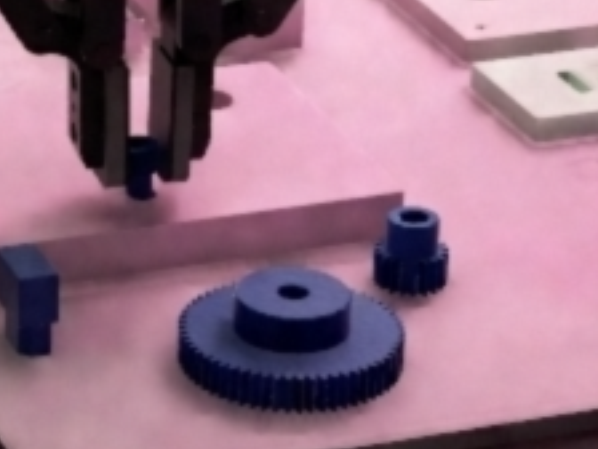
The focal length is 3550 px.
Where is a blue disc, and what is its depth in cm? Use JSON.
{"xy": [268, 362], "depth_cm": 93.8}
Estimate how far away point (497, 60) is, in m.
1.14
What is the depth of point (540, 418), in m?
0.93
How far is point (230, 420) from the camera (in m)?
0.93
